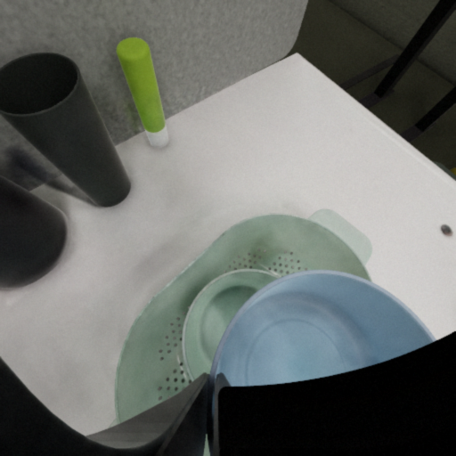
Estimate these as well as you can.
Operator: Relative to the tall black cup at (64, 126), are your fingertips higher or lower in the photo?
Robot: lower
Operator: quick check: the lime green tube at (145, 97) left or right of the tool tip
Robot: left
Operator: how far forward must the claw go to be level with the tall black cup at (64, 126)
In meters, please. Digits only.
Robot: 0.149
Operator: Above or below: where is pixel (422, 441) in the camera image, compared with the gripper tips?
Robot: below
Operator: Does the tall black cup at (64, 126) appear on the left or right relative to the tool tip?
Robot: left
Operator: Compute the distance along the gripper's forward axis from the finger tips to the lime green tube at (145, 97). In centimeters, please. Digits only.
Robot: 26.6
